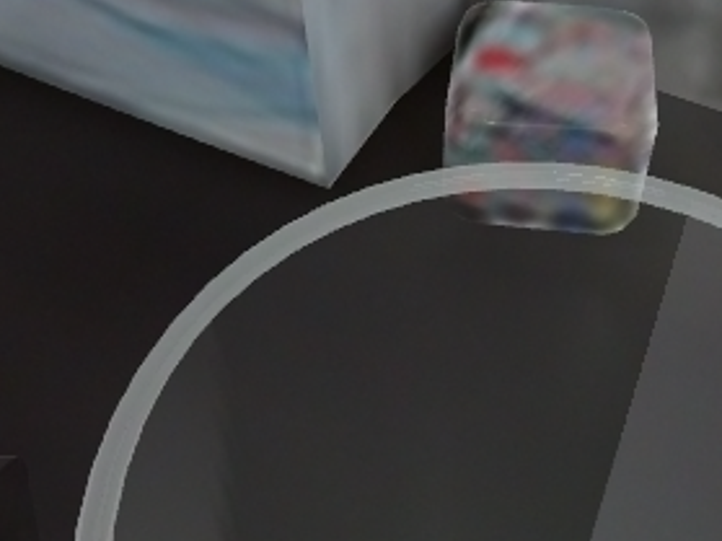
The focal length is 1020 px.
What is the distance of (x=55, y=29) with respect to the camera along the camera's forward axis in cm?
26.4

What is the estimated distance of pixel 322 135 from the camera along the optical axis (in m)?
0.244

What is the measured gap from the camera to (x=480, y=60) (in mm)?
230

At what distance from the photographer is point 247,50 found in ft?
0.758

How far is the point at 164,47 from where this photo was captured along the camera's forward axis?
0.807 feet

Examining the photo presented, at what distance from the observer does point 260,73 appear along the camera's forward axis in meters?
0.236
